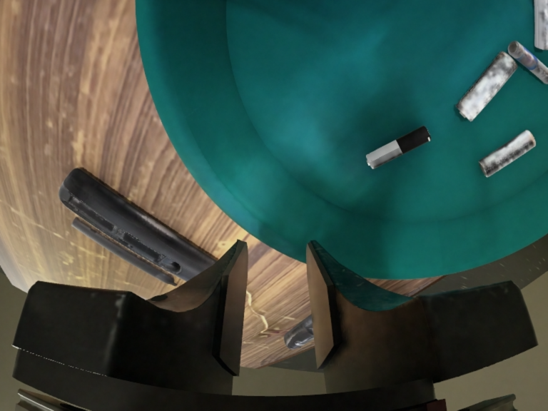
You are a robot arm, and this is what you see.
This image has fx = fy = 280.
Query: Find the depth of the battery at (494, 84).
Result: 11.7 centimetres.
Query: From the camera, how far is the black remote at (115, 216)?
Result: 21.6 centimetres.
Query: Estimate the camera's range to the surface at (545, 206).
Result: 16.4 centimetres.
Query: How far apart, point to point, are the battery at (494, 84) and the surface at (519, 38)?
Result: 4.1 centimetres.
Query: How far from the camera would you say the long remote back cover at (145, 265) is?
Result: 29.8 centimetres.
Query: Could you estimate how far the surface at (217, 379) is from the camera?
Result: 8.0 centimetres.
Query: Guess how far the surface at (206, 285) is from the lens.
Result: 8.7 centimetres.
